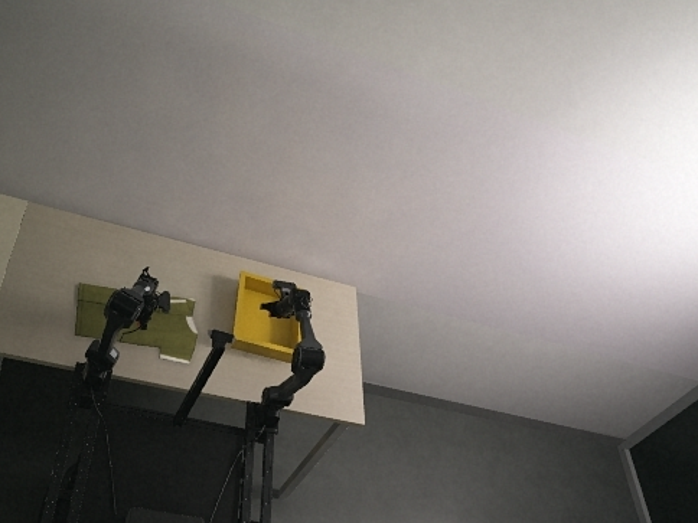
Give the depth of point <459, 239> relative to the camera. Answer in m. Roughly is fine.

3.4 m

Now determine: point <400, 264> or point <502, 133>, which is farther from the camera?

point <400, 264>

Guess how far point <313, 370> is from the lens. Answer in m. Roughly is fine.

2.6 m

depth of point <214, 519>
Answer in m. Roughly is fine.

2.6 m

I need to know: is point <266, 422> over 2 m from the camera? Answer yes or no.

yes

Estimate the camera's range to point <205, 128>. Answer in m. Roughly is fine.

2.9 m

